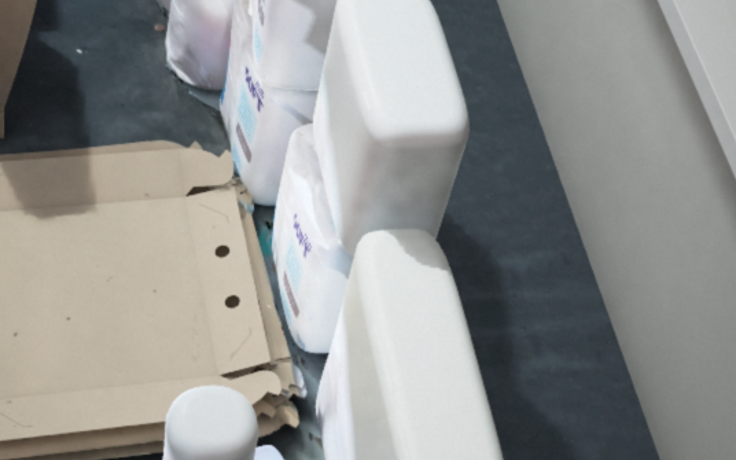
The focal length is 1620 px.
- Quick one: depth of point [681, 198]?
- 5.6 ft
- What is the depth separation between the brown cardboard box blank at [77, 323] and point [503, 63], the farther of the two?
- 1.3 ft
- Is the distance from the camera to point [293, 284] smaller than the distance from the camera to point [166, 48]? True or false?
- true
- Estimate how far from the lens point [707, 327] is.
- 5.5 ft
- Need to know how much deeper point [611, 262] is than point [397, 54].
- 1.3 ft
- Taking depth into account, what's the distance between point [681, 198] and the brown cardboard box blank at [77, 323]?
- 2.1 ft
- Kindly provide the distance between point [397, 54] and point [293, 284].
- 1.1 ft
